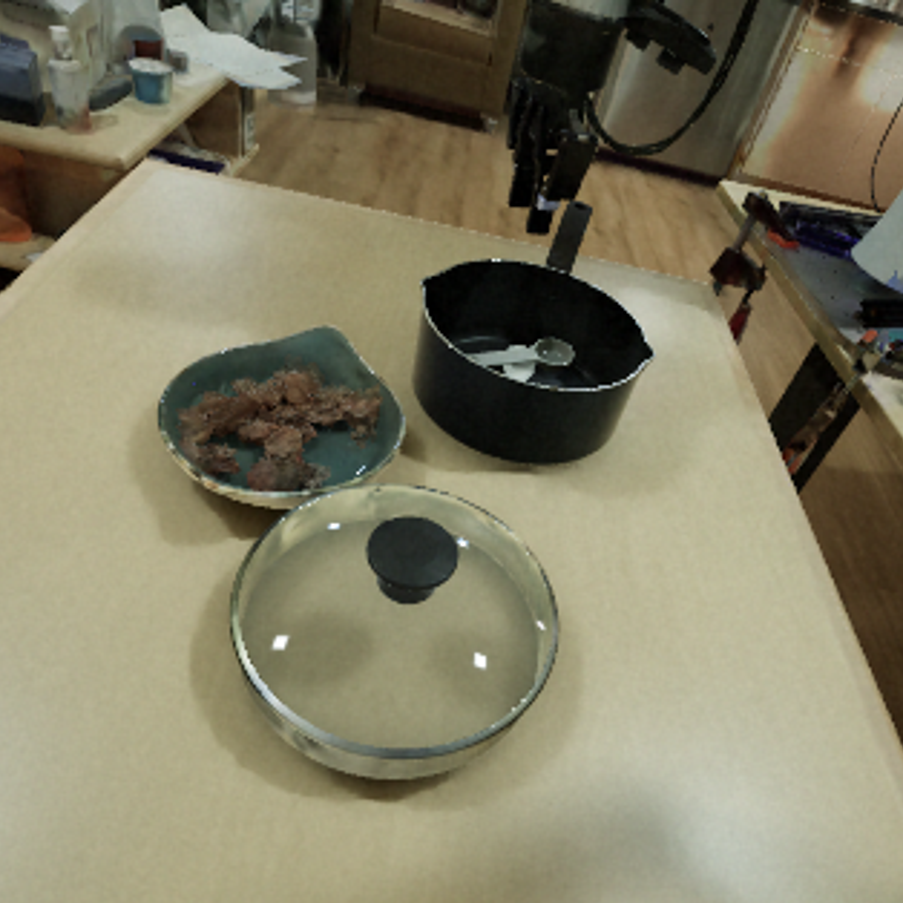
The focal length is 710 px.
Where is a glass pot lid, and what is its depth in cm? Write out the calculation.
Location: (421, 662)
Edges: (230, 631), (557, 631)
Size in pixels = 557 - 230 = 327 px
Actual size ~ 19.6 cm
Depth = focal length * actual size / size in pixels = 710 * 19.6 / 327 = 42.6 cm
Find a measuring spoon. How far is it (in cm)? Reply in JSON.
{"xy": [547, 355], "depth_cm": 74.4}
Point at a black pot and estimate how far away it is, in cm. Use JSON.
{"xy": [504, 320], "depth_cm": 74.3}
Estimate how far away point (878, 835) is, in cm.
44.2
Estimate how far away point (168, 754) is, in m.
0.385
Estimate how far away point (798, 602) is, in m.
0.573
